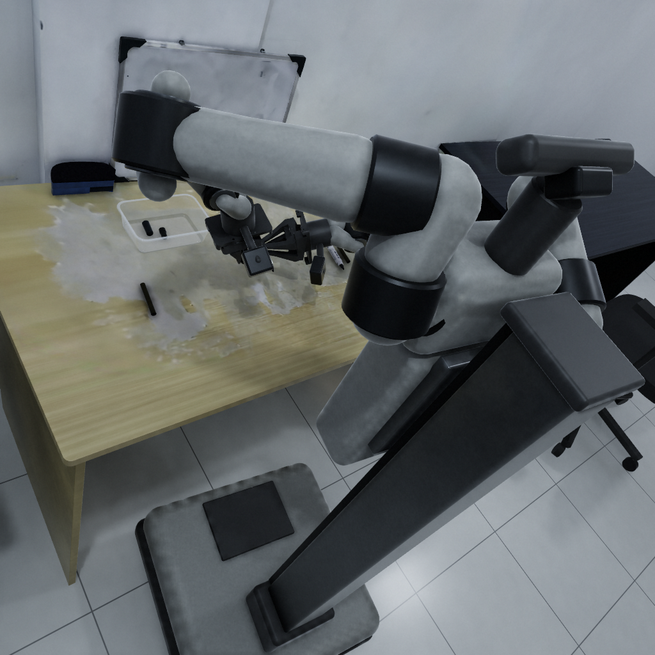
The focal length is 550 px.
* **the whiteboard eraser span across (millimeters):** 63
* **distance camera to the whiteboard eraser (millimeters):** 1092
